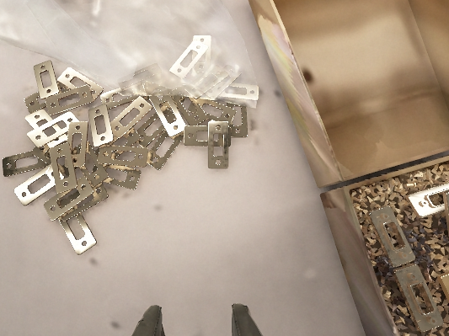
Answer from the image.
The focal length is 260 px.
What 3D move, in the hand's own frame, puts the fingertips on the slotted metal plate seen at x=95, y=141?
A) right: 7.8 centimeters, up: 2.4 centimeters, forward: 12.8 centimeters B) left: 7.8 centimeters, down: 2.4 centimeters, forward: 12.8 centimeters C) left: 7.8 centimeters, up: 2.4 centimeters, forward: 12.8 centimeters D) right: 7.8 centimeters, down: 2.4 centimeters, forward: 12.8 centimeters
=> C
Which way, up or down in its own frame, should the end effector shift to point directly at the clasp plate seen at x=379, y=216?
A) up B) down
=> B
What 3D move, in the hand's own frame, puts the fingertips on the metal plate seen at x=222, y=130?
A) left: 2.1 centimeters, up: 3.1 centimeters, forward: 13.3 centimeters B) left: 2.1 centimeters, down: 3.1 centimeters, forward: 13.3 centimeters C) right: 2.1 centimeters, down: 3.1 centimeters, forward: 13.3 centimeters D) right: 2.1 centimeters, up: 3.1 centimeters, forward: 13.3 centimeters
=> D
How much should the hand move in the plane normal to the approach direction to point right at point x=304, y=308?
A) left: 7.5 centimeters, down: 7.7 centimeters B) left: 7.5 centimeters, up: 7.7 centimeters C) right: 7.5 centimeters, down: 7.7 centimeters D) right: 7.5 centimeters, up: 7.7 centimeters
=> C
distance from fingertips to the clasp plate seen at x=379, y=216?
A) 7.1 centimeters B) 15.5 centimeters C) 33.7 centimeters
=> B
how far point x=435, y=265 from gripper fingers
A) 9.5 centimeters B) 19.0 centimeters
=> B
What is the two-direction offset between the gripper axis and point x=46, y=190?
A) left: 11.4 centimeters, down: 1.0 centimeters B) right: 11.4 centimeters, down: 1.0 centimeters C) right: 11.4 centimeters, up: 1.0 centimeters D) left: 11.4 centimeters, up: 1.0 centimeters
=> A
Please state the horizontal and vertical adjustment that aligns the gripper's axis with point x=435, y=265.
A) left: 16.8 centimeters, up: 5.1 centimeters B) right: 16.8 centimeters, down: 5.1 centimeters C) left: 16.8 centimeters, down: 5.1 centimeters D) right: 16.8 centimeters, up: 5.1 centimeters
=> B
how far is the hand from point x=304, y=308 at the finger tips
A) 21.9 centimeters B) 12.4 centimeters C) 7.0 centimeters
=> B
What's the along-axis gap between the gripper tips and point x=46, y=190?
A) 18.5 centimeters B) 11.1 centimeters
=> B
